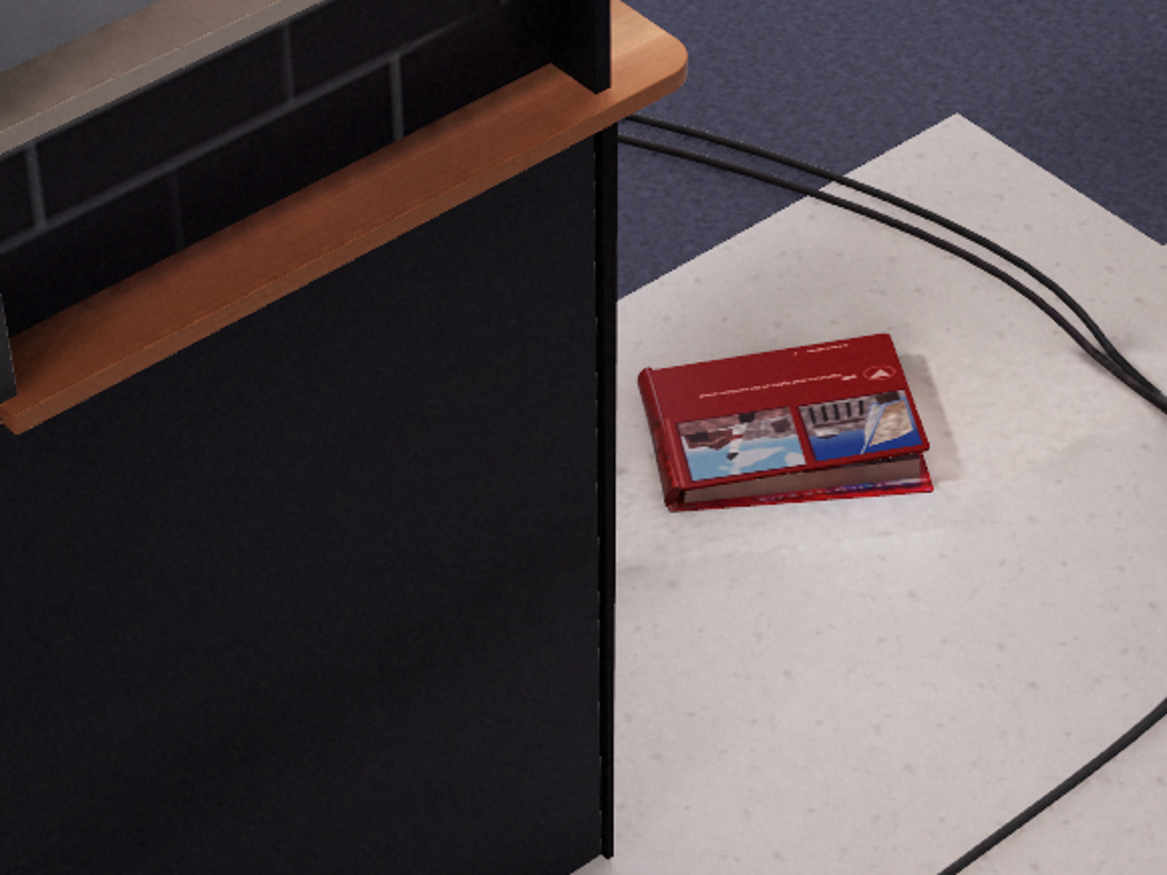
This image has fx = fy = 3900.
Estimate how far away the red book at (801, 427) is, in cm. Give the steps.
Real size: about 16.6 cm
Opposite edges: (654, 449), (917, 411)
Size in the image = sqrt((917 - 654)^2 + (449 - 411)^2) = 266 px
Depth = focal length * real size / size in the image = 3900 * 16.6 / 266 = 243.4 cm
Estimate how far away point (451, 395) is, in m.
1.863
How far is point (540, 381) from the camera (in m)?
1.906
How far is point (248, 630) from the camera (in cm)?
185.1
